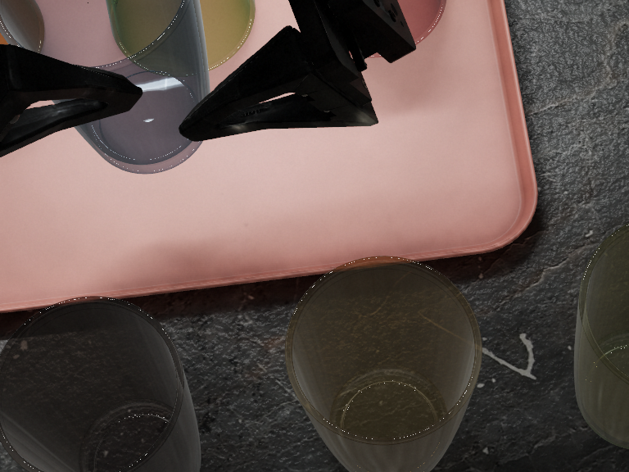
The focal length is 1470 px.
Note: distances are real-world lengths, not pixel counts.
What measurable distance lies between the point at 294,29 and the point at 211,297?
0.244 metres

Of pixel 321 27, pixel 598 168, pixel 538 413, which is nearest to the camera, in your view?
pixel 321 27

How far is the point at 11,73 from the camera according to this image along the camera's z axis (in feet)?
1.758

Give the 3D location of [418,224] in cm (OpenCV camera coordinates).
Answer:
(5.7, -0.6, 79.8)

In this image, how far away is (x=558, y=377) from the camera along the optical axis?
0.765 meters

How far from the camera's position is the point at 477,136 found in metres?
0.815

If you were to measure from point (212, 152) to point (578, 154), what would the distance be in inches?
7.99

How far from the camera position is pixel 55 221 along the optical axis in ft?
2.666

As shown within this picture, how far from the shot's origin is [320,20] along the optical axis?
581 mm

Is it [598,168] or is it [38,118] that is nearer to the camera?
[38,118]

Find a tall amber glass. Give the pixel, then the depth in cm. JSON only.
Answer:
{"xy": [399, 363], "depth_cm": 75.6}

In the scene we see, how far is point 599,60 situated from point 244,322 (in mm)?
250

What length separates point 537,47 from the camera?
837 millimetres

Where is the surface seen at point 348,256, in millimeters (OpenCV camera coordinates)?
(18, 11, 793)

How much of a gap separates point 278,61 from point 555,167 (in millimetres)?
267

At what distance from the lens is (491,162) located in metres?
0.808

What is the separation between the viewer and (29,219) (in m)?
0.814
